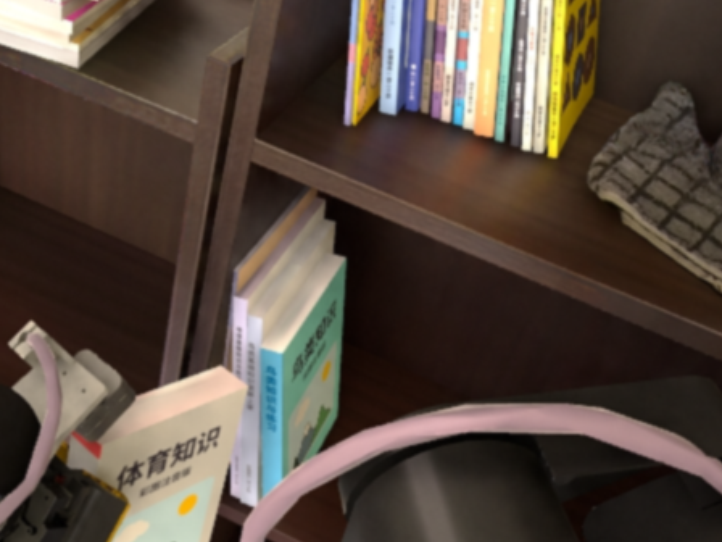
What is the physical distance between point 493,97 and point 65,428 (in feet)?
1.243

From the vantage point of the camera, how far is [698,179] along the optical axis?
2.064 feet

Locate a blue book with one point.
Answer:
(398, 0)

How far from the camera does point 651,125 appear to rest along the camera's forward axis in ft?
2.295

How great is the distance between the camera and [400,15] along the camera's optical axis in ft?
2.028

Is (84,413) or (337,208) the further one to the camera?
(337,208)

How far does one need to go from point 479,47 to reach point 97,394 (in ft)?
1.181

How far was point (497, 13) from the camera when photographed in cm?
62.0

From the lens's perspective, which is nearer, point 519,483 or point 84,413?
point 519,483

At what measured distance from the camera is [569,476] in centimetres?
24.0

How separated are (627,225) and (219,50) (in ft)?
0.996

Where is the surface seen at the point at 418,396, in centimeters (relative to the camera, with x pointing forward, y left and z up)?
(98.9, -6.5, -14.1)

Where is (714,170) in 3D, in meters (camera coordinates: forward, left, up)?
(0.654, -0.259, 0.074)

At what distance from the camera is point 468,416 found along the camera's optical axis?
0.230 m

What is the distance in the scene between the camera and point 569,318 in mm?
906

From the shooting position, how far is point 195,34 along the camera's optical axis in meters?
0.685

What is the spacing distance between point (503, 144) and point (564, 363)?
348mm

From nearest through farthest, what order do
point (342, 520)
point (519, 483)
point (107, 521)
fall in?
1. point (519, 483)
2. point (107, 521)
3. point (342, 520)
